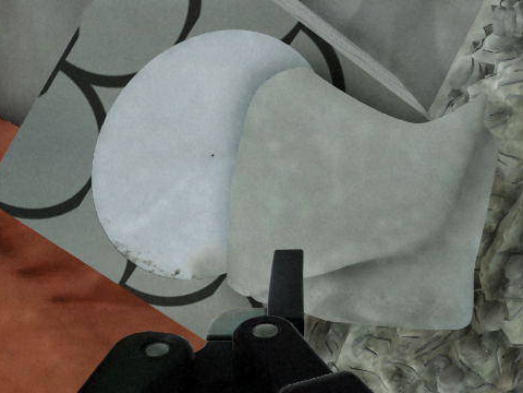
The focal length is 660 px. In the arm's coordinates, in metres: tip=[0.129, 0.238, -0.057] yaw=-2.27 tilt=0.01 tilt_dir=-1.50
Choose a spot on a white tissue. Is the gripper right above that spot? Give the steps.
White tissue: pixel (385, 183)
Going straight down, the gripper lands at: (397, 238)
Gap right in the picture ≈ -0.004 m
Gap up in the picture ≈ 0.016 m
Picture right, in the arm's axes = (cos(yaw), sin(yaw)) = (cos(-2.27), sin(-2.27)) = (-0.644, -0.765)
Picture up, in the arm's axes = (-sin(yaw), cos(yaw)) = (0.765, -0.644)
Move = gap right × picture right + gap up × picture up = -0.004 × (-0.644, -0.765) + 0.016 × (0.765, -0.644) = (0.015, -0.007) m
Target = tip + move = (0.129, 0.238) + (0.015, -0.007) = (0.144, 0.231) m
Distance to move = √(0.015² + (-0.007)²) = 0.017 m
Lined up (within 0.02 m)? 0.017 < 0.02, so yes
